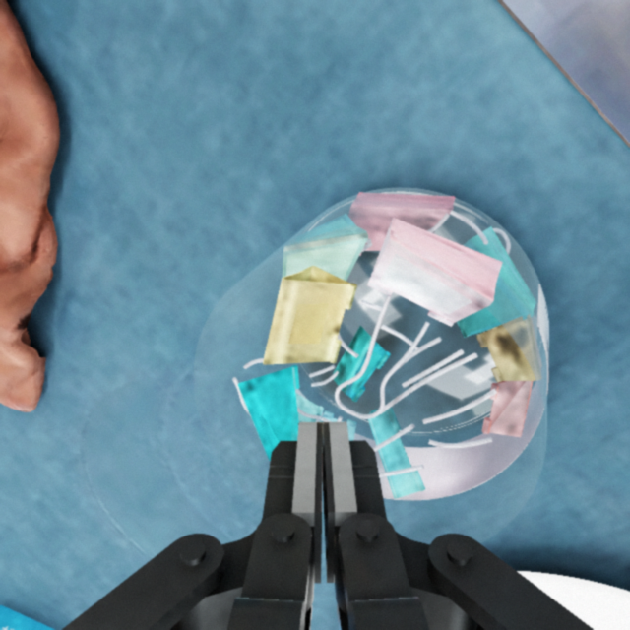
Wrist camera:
Operator: distance camera the yellow binder clip near (297, 340)
I need it in centimeters. Roughly is fine.
Robot: 18cm
Operator: distance camera pixel (240, 45)
I need it in centimeters. Roughly is fine.
Robot: 19cm
Operator: distance camera pixel (334, 289)
I need it in centimeters. Roughly is fine.
Robot: 16cm
Operator: distance camera pixel (32, 552)
I need it in centimeters. Roughly is fine.
Robot: 36cm
